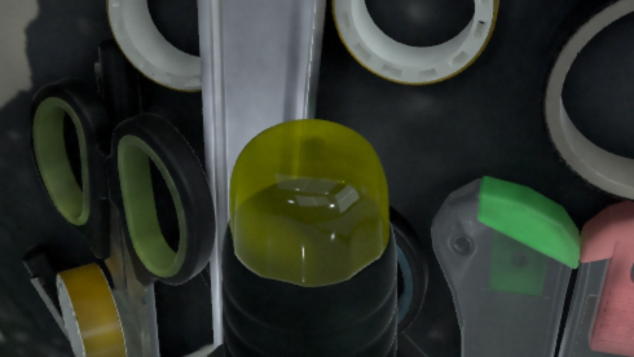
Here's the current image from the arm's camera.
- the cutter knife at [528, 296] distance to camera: 7 inches
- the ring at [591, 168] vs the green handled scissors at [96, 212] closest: the ring
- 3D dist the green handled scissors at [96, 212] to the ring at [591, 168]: 5 inches
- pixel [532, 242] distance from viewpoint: 7 inches
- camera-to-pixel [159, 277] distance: 8 inches
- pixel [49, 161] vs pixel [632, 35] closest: pixel [632, 35]
